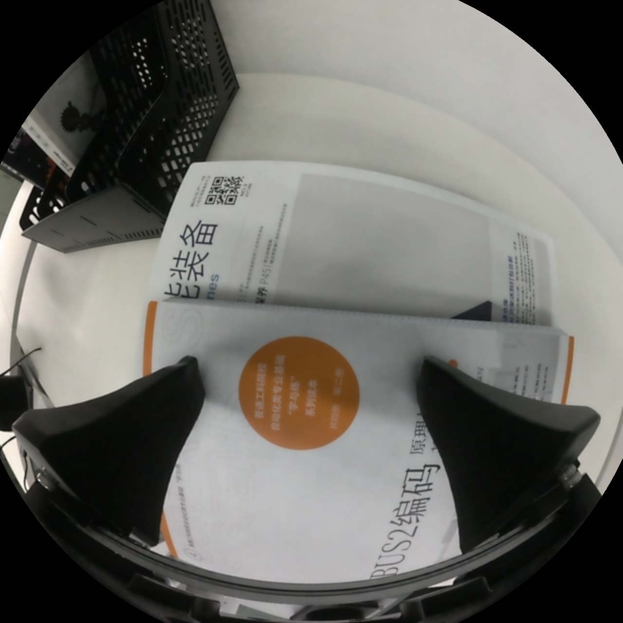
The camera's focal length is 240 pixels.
(1) What distance separates the black book stand at column 145, row 208 from the camera?
Options: 235 mm | 50 mm | 140 mm | 84 mm
Solution: 140 mm
(2) What distance separates the point at column 228, row 315 from the camera?
Options: 98 mm | 156 mm
Solution: 98 mm
(3) What distance separates the point at column 312, row 389 from the camera?
Options: 93 mm | 180 mm | 48 mm | 25 mm
Solution: 93 mm
(4) What distance separates the point at column 398, row 230 from the camera?
Options: 120 mm | 236 mm
Solution: 120 mm
(5) What distance separates the point at column 442, row 477 from the camera?
Options: 85 mm | 135 mm
Solution: 85 mm
(6) What distance separates the point at column 379, row 333 from the camera?
Options: 59 mm | 94 mm
Solution: 94 mm
(7) How far back from the lens is the point at column 108, row 193?
Options: 65 mm | 307 mm | 110 mm | 184 mm
Solution: 110 mm
(8) Give the depth of the point at column 166, row 170 relative to the camera.
Options: 137 mm | 208 mm | 318 mm
Solution: 208 mm
